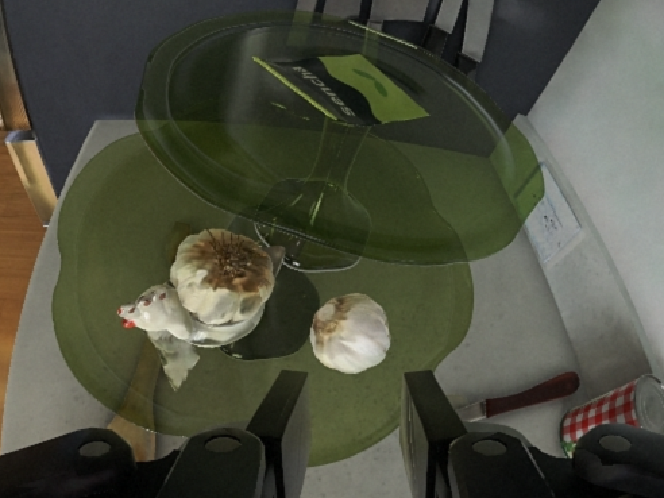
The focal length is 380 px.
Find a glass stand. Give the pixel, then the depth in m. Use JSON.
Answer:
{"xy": [390, 177], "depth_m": 0.149}

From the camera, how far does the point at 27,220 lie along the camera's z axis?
1.29 metres

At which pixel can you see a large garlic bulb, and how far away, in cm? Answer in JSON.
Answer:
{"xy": [222, 289], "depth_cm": 16.8}

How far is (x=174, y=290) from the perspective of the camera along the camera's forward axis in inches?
6.77

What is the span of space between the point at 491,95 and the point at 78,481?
0.60 metres

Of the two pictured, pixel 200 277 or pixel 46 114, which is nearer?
pixel 200 277

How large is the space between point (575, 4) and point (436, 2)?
0.20 m

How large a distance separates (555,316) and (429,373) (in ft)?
1.46

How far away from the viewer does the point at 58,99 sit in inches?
16.15

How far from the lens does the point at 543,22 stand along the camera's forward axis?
1.295 ft

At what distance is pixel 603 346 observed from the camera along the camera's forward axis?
362 mm

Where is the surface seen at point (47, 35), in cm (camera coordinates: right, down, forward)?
(-35.9, -26.6, 33.2)

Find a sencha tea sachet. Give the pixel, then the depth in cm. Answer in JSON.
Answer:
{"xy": [369, 100], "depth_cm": 17.6}

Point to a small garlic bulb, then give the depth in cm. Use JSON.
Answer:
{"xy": [365, 336], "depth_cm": 19.2}

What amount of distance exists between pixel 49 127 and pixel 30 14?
0.18m

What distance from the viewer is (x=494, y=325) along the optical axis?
405 millimetres

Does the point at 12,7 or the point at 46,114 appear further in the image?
the point at 46,114

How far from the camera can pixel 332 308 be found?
0.20 meters

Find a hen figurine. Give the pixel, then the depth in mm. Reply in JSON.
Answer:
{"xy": [165, 300], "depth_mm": 164}

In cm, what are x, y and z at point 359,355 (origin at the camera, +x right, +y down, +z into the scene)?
(1.4, 5.6, 19.4)

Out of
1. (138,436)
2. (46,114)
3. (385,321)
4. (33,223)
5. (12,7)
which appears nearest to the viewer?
(385,321)

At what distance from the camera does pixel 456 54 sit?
1.424ft

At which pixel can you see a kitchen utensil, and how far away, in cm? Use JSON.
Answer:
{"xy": [493, 408], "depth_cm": 33.3}
